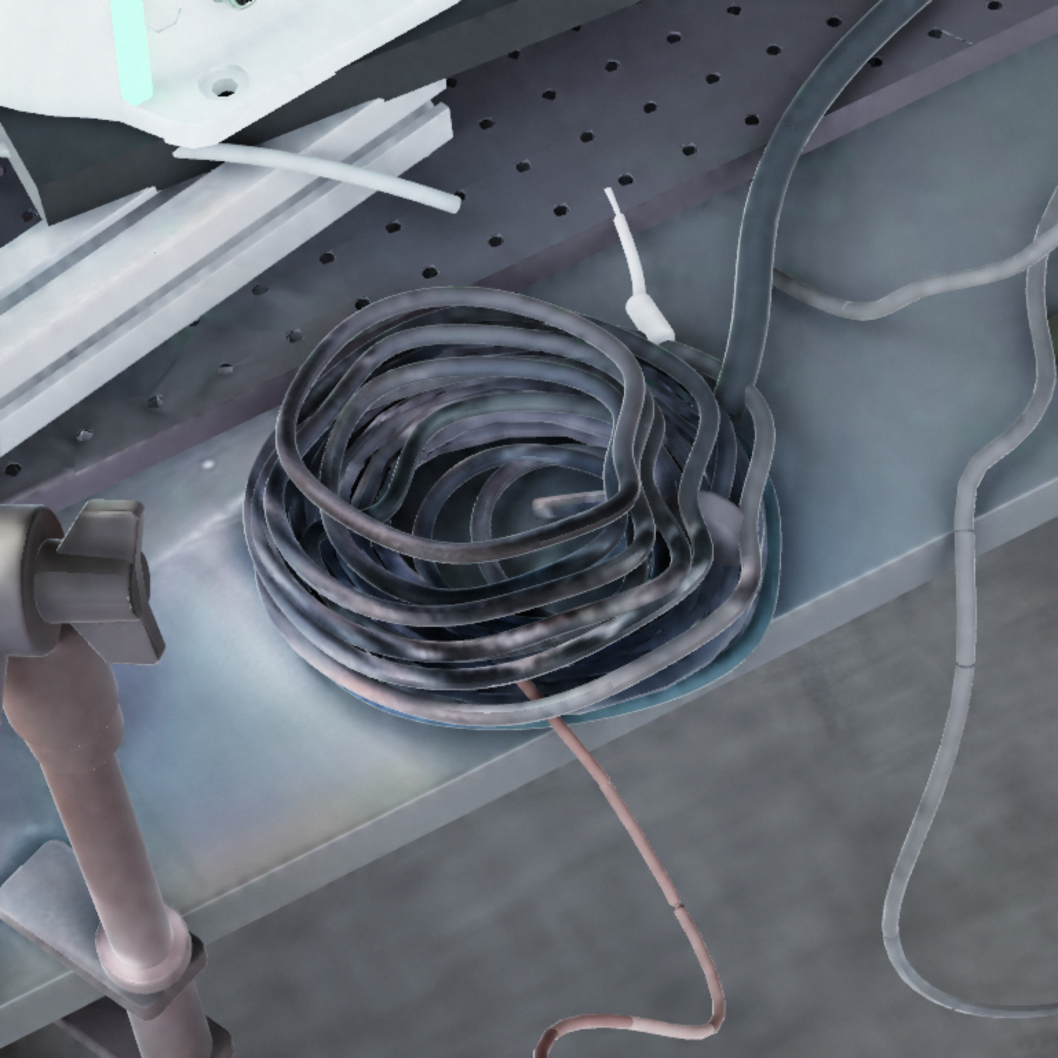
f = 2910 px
the dark cable coil seen at x=566, y=382 range from camera = 90.8 cm.
the dark cable coil seen at x=566, y=382 width, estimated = 16.5 cm.
